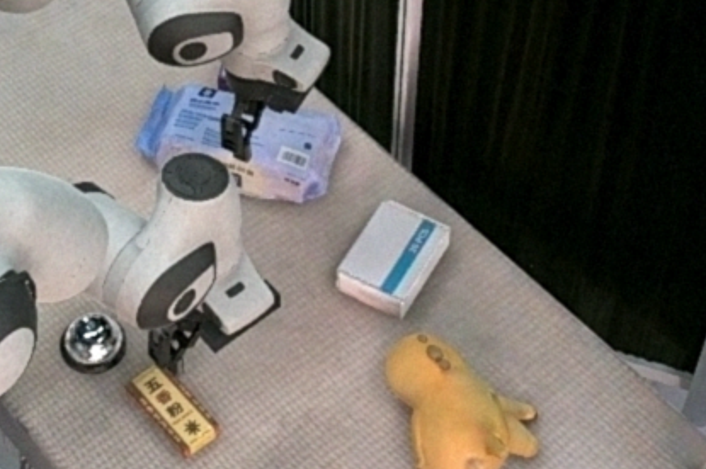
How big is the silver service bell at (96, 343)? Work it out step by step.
True span ≈ 8.3 cm
Opposite edges: (59, 343), (127, 343)
Apparent span = 127 - 59 = 68 px
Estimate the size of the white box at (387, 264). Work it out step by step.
True span ≈ 13.5 cm
Opposite edges: (364, 302), (420, 213)
Apparent span = √((420 - 364)² + (302 - 213)²) = 105 px
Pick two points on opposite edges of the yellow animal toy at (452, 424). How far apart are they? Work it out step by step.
True span ≈ 17.1 cm
Opposite edges: (386, 376), (503, 461)
Apparent span = √((503 - 386)² + (461 - 376)²) = 145 px
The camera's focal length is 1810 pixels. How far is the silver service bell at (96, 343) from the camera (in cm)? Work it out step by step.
Depth = focal length × true span / apparent span = 1810 × 8.3 / 68 = 220.9 cm
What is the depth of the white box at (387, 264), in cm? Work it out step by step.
Depth = focal length × true span / apparent span = 1810 × 13.5 / 105 = 232.7 cm
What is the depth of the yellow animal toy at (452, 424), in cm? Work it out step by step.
Depth = focal length × true span / apparent span = 1810 × 17.1 / 145 = 213.5 cm
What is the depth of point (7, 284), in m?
1.444
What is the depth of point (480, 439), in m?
2.034
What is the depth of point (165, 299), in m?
1.784
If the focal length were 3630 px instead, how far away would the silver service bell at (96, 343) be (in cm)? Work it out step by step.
Depth = focal length × true span / apparent span = 3630 × 8.3 / 68 = 443.1 cm
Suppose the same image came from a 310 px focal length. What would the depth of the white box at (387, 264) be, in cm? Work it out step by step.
Depth = focal length × true span / apparent span = 310 × 13.5 / 105 = 39.9 cm
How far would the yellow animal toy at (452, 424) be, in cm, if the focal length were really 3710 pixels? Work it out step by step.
Depth = focal length × true span / apparent span = 3710 × 17.1 / 145 = 437.5 cm
